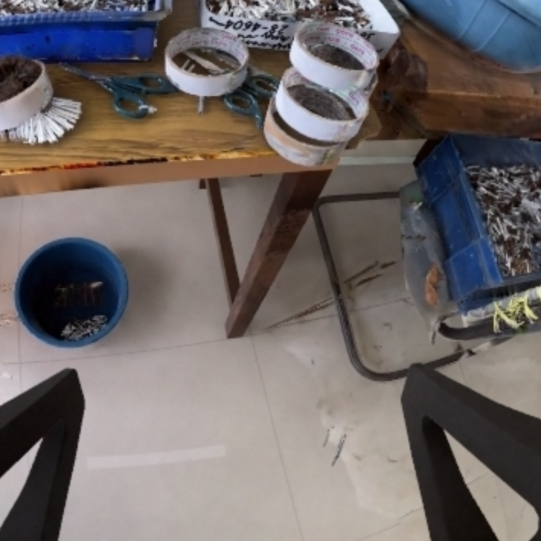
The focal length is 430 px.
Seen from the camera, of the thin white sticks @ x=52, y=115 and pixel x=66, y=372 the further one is the thin white sticks @ x=52, y=115.
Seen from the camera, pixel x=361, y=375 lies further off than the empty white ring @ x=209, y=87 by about 77 cm.
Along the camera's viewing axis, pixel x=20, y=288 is 95 cm out.
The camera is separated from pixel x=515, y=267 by 72 cm.
